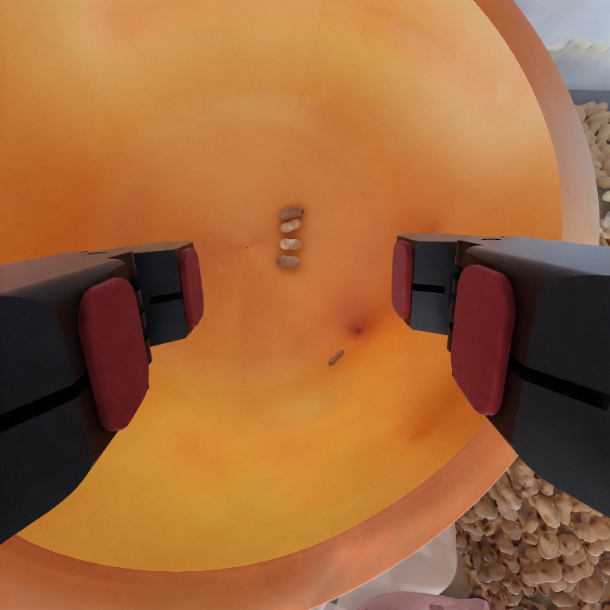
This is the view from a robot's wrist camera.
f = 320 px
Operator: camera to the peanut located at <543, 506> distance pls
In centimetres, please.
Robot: Maybe 32.8 centimetres.
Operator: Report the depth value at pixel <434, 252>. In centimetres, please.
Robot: It's about 12.6 centimetres away.
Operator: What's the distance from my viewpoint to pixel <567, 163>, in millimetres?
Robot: Depth: 218 millimetres.
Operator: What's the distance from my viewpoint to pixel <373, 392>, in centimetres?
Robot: Approximately 27.6 centimetres.
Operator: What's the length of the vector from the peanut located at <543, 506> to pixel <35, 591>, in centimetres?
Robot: Looks like 41.6 centimetres.
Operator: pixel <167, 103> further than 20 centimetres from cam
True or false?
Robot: True
